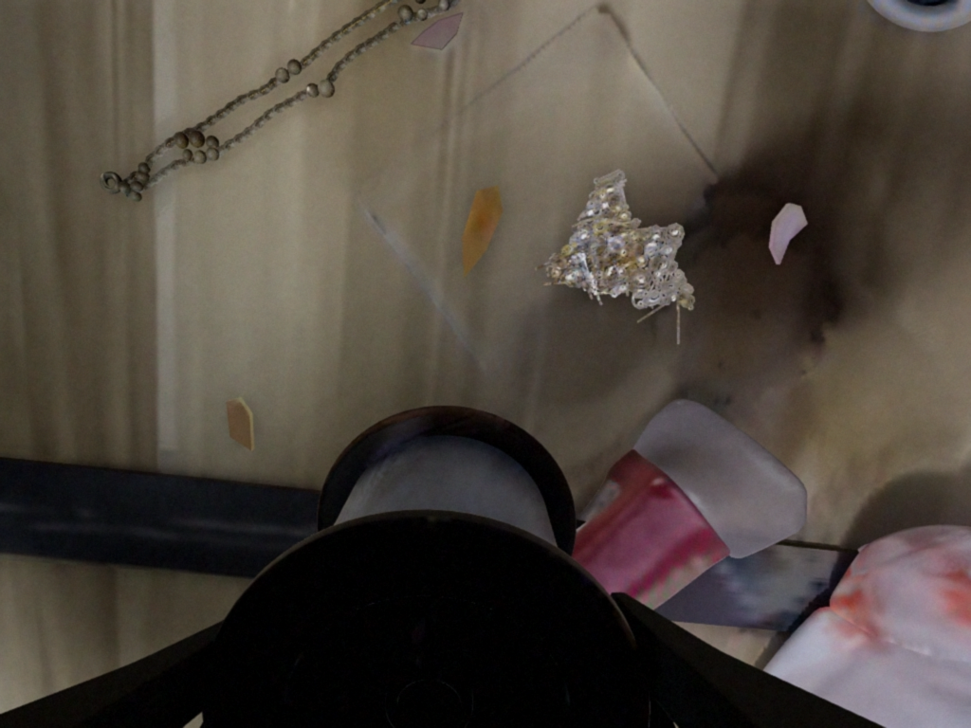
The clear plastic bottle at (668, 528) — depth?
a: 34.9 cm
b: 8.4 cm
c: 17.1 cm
c: 17.1 cm
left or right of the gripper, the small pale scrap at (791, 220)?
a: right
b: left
a: right
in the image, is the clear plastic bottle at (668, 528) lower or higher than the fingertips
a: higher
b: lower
a: higher
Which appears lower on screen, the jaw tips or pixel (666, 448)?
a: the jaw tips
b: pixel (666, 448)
a: the jaw tips
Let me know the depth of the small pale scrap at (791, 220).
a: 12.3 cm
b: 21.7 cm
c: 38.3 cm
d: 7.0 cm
b: 21.7 cm
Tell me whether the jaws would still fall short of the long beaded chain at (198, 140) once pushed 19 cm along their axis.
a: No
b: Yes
a: No
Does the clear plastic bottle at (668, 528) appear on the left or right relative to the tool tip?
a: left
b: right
b: right
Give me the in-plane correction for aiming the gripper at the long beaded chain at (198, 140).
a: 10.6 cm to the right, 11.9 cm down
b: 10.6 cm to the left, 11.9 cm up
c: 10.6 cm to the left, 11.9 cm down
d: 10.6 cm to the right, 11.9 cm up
b: 10.6 cm to the left, 11.9 cm up
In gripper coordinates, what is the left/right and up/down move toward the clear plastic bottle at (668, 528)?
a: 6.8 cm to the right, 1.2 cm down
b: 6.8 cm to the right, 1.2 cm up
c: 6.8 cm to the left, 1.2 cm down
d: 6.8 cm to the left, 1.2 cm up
a: 6.8 cm to the right, 1.2 cm down
